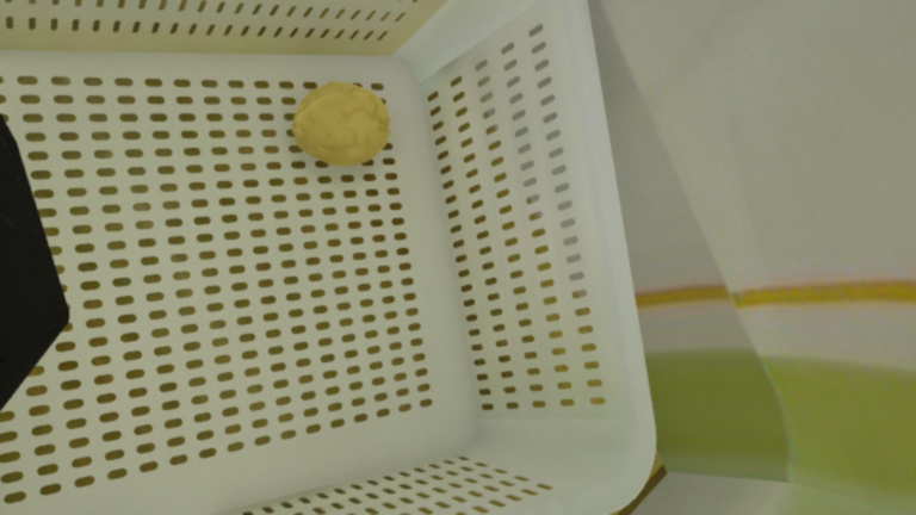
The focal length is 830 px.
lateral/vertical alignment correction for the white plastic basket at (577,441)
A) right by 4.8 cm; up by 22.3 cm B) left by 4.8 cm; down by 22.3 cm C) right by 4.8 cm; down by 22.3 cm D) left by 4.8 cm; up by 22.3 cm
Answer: C
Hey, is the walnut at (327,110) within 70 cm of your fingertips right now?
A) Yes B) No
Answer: A
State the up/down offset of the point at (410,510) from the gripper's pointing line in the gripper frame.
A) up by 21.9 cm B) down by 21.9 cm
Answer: B
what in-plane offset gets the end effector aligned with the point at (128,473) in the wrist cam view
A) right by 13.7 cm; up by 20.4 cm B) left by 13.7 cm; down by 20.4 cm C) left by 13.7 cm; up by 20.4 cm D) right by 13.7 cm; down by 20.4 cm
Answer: B
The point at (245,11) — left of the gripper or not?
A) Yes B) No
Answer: A
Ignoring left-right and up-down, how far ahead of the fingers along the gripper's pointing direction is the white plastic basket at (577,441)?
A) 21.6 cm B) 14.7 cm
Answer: A
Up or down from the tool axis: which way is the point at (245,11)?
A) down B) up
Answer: A
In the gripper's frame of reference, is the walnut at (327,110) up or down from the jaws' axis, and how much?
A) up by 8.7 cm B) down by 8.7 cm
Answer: B
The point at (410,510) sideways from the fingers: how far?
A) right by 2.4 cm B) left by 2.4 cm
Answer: B
